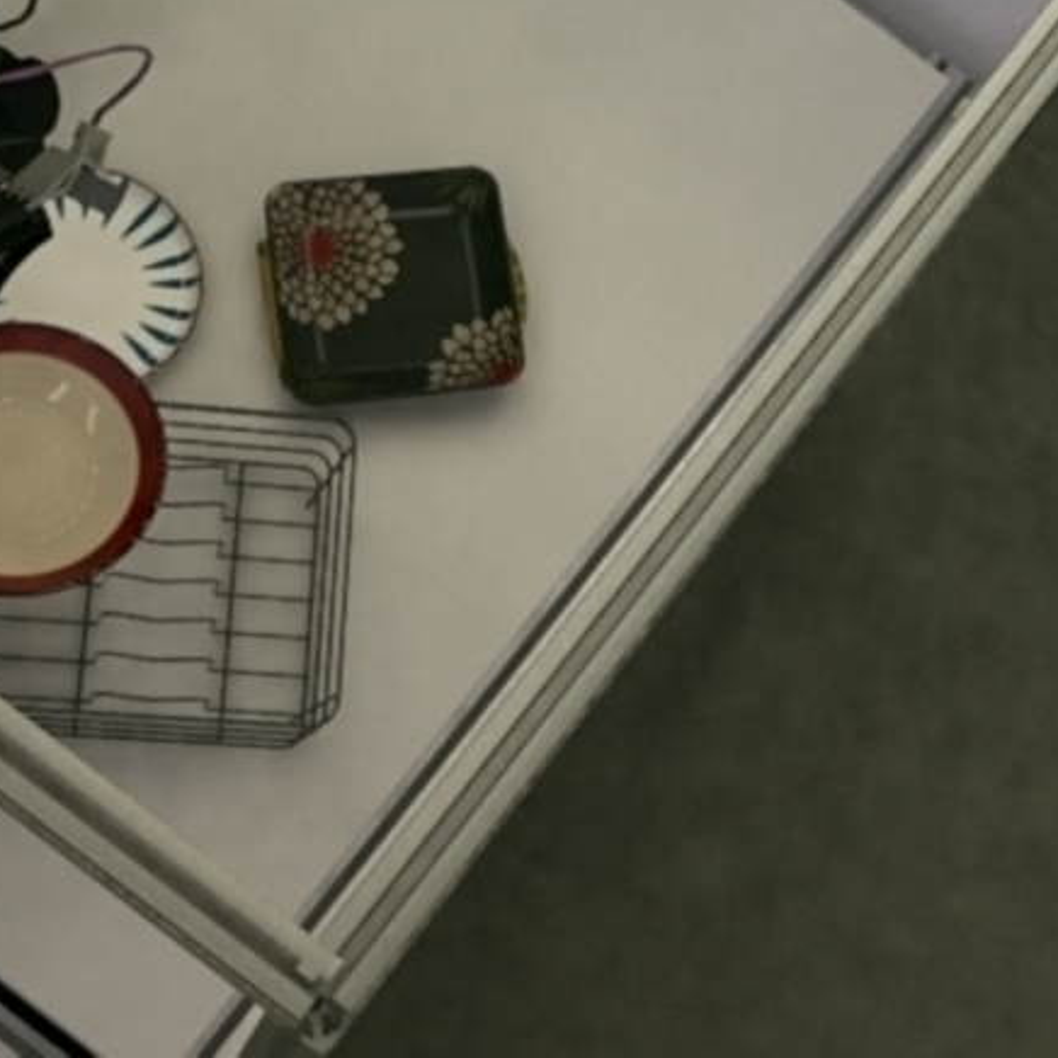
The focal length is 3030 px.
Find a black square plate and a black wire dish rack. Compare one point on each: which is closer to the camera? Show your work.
Black square plate: pixel (433, 282), depth ≈ 248.4 cm
Black wire dish rack: pixel (311, 726), depth ≈ 222.1 cm
Compare the depths: 222.1 < 248.4
Closer: black wire dish rack
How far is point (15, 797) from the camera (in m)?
1.253
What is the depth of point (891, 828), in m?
3.227
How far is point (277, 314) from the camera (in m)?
2.424
